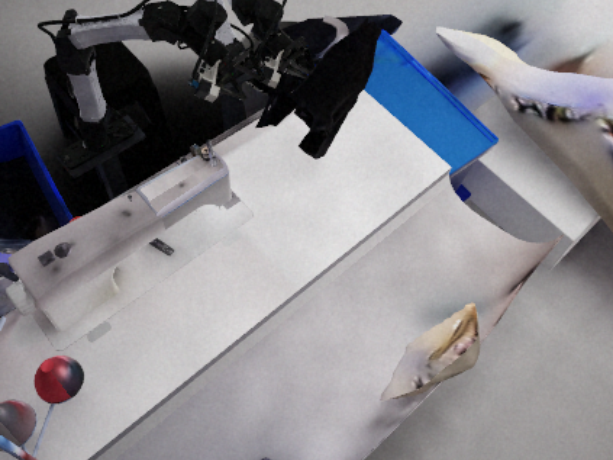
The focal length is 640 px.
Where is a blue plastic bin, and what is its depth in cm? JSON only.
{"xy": [10, 145], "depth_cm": 231.0}
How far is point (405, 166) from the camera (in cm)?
190.4
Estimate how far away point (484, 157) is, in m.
2.565
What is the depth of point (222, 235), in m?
1.698
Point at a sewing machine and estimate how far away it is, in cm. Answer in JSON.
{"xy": [184, 205], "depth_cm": 152.0}
